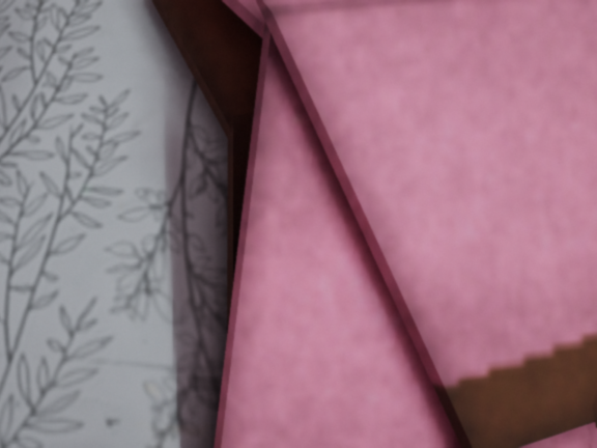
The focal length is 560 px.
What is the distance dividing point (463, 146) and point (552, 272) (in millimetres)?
25

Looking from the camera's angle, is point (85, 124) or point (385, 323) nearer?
point (385, 323)

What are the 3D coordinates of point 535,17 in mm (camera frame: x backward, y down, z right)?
(-92, -33, 38)

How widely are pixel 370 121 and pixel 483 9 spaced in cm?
2.6

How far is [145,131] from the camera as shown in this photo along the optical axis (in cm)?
11.6

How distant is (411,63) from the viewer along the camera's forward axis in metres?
0.09

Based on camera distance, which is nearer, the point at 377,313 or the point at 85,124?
the point at 377,313

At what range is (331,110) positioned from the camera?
8.9 cm

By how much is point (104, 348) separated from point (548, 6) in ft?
0.32

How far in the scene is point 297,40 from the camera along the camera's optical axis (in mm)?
88

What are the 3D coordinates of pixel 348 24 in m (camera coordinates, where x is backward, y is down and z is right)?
(-0.089, -0.032, 0.008)

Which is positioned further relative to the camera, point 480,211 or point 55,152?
point 55,152

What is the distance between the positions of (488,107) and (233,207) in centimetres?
4.9

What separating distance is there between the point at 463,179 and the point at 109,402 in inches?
2.94

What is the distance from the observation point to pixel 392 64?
3.53 inches

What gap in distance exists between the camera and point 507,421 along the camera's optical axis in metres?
0.09

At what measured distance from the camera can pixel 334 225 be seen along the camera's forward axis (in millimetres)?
93

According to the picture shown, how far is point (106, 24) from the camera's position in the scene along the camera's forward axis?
121 mm

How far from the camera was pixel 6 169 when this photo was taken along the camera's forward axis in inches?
4.37

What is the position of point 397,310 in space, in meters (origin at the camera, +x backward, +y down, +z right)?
(-0.094, 0.015, 0.017)

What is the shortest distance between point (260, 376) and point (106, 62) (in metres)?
0.07
